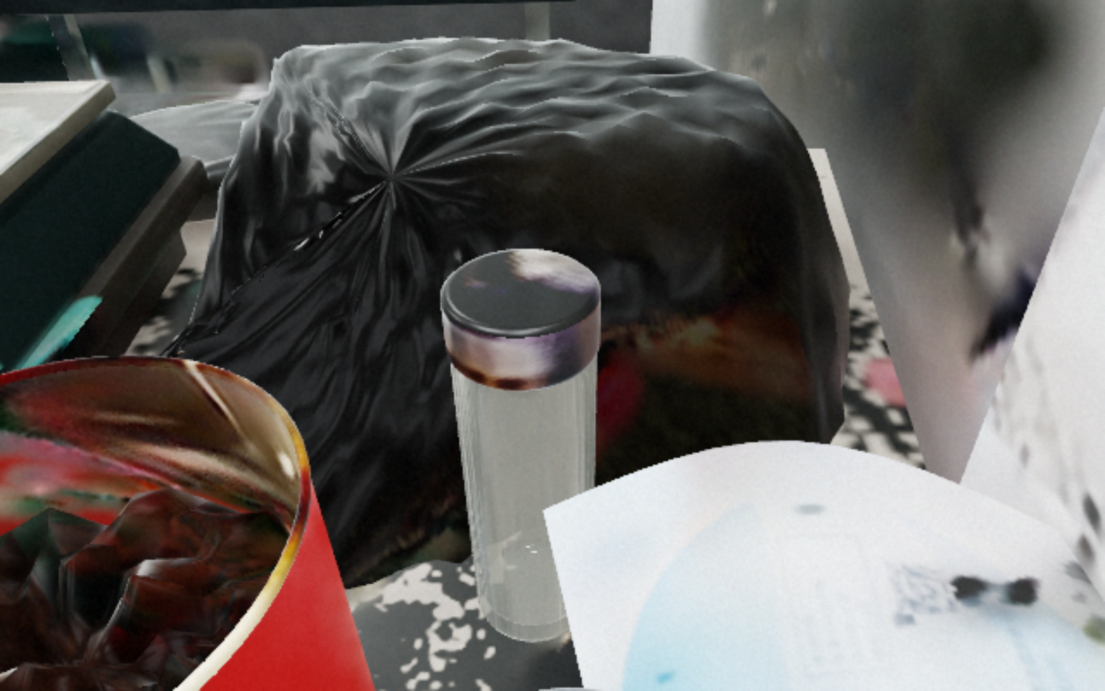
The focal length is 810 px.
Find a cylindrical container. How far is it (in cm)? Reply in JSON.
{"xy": [539, 444], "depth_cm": 32.0}
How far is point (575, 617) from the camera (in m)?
0.30
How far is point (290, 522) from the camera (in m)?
0.31
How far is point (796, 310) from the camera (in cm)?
47.9
